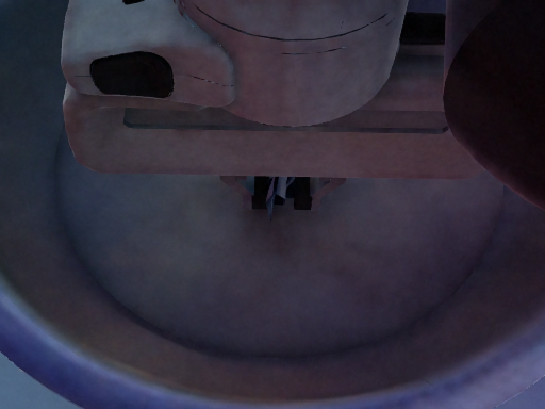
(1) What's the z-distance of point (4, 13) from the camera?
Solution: 42.3 cm
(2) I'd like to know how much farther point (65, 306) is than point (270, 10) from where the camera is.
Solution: 12.1 cm
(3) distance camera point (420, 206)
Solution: 41.2 cm
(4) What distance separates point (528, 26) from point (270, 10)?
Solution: 10.4 cm
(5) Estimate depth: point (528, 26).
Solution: 12.9 cm
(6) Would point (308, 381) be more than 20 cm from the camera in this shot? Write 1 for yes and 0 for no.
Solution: 1
